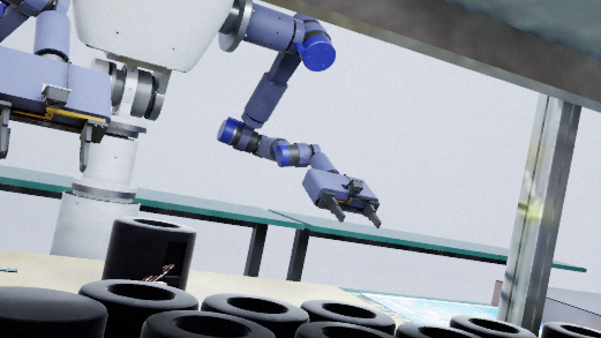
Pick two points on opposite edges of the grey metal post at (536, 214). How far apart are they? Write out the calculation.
True span ≈ 5.2 cm
Endpoints: (516, 211), (560, 219)
Apparent span = sqrt((560 - 516)^2 + (219 - 211)^2) = 45 px
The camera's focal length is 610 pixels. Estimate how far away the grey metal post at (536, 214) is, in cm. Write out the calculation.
Distance from the camera = focal length * true span / apparent span = 610 * 5.2 / 45 = 70.5 cm
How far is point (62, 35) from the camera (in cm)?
86.3
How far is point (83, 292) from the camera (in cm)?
44.0
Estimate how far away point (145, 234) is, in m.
0.626
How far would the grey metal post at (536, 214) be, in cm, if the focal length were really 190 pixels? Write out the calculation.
Distance from the camera = focal length * true span / apparent span = 190 * 5.2 / 45 = 22.0 cm
